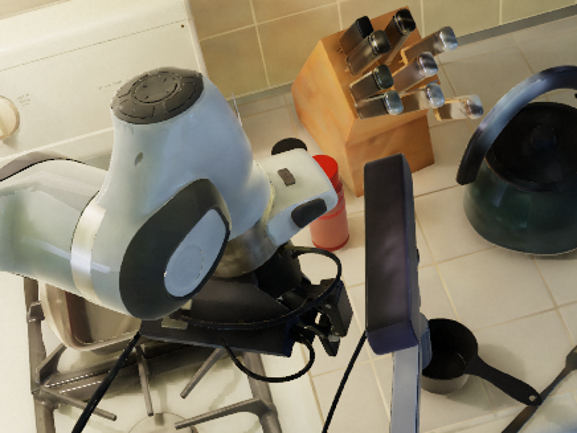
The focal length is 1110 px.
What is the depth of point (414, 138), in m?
1.36
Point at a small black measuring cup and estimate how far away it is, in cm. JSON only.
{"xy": [447, 362], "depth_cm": 121.0}
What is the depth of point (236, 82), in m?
1.50
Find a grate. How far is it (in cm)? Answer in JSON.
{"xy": [49, 376], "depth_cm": 128.0}
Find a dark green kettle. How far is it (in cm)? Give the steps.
Position in the image: (535, 155)
Edge pixels: (524, 253), (561, 66)
Span in the image = sqrt((561 - 524)^2 + (253 - 66)^2) = 191 px
Actual span: about 22.1 cm
Depth = focal length * actual span / span in the image = 1110 * 22.1 / 191 = 128.4 cm
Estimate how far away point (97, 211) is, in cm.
78.4
